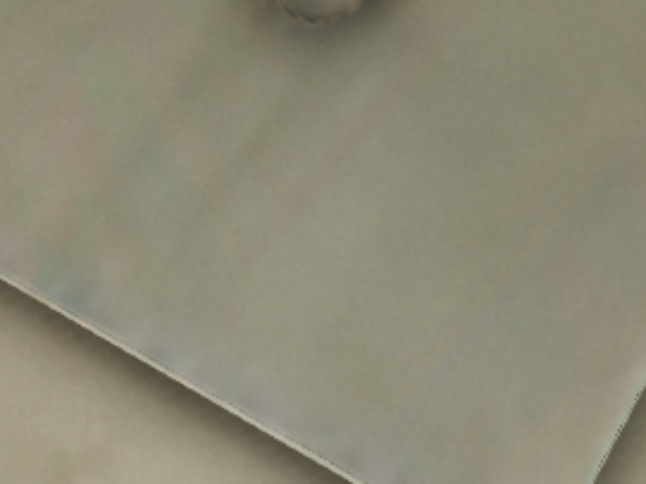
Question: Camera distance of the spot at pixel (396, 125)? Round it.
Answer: 8 in

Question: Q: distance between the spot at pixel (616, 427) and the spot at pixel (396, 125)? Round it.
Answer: 2 in

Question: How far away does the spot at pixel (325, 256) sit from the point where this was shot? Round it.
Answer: 7 in

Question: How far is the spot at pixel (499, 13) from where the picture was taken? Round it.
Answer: 8 in

